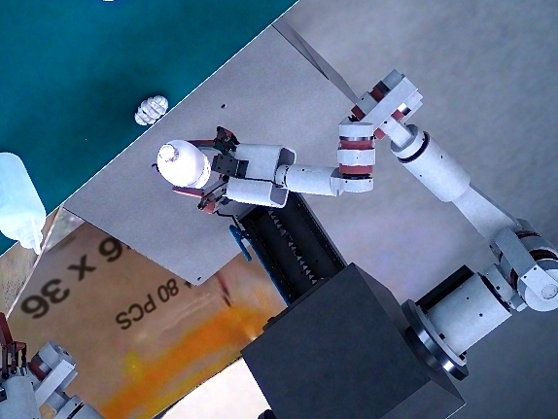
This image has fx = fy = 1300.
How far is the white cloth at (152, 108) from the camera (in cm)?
209.4
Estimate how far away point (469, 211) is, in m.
2.214
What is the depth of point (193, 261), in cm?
293.2
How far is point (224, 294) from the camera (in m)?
3.034
